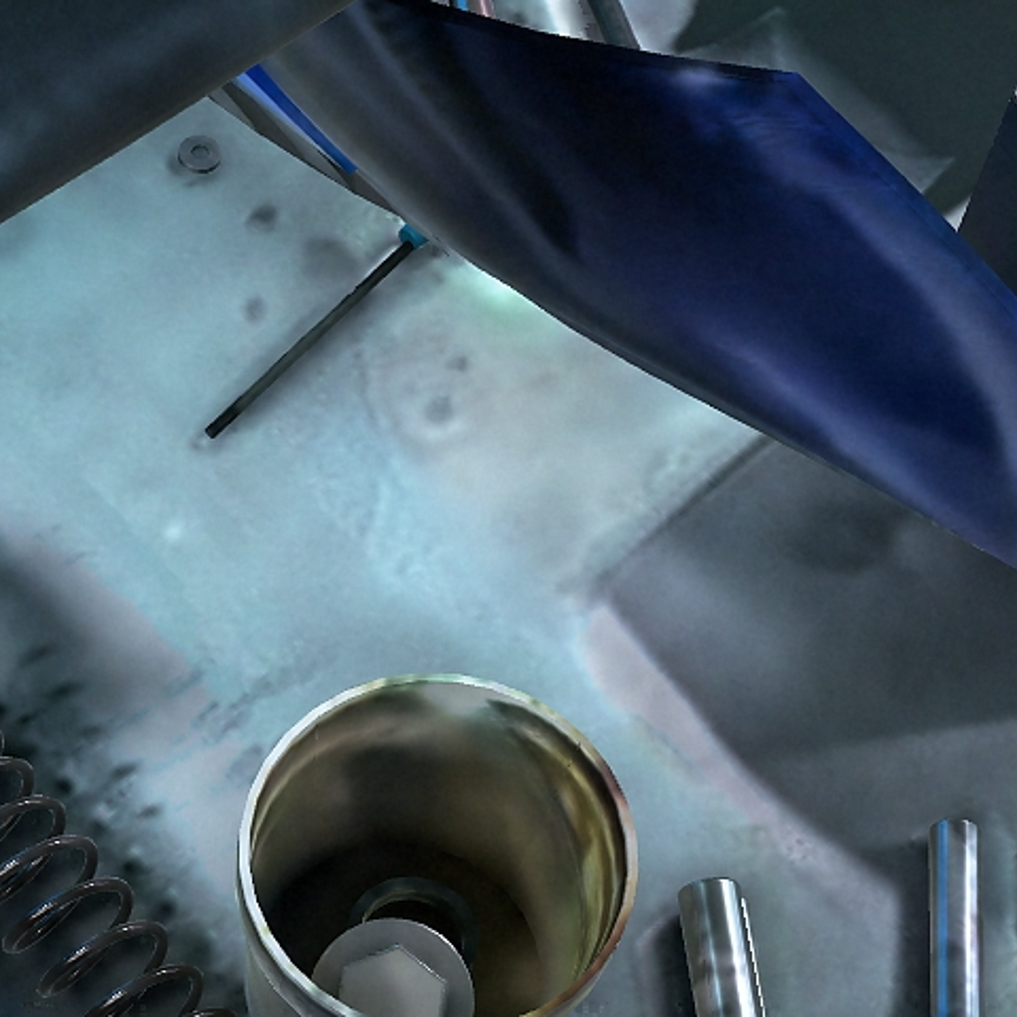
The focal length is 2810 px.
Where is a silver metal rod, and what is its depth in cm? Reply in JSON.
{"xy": [967, 844], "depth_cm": 73.9}
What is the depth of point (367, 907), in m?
0.717
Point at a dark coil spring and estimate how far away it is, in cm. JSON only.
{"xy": [5, 821], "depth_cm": 72.6}
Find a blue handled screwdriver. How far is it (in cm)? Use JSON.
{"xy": [257, 388], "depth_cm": 80.3}
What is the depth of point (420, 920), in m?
0.725
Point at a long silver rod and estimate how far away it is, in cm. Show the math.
Position in the image: (712, 929)
Edge pixels: (686, 956), (756, 943)
Apparent size = √((756 − 686)² + (956 − 943)²) = 71 px
Physical size ≈ 1.8 cm
Depth = focal length × physical size / apparent size = 2810 × 1.8 / 71 = 71.2 cm
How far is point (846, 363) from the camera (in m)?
0.473
